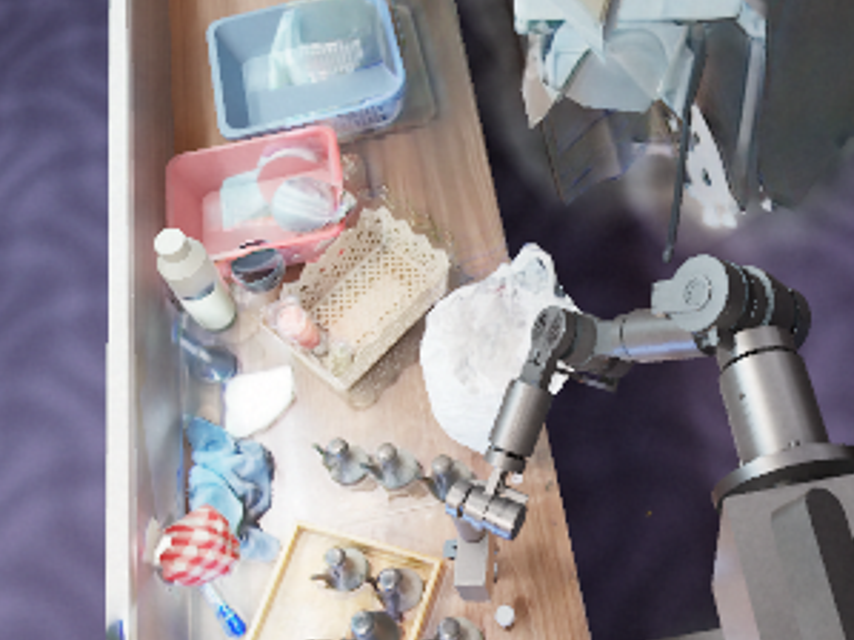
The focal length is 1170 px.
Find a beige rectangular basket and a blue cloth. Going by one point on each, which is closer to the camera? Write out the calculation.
Beige rectangular basket: pixel (392, 261), depth: about 211.5 cm
Blue cloth: pixel (235, 472), depth: about 186.4 cm
Comparison: 186.4 < 211.5
Closer: blue cloth
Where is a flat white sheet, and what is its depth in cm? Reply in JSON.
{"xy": [244, 392], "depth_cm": 199.5}
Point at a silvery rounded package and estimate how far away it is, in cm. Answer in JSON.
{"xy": [304, 207], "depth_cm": 205.6}
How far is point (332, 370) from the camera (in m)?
2.011
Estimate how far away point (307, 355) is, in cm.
199.5
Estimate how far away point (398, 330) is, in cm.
201.1
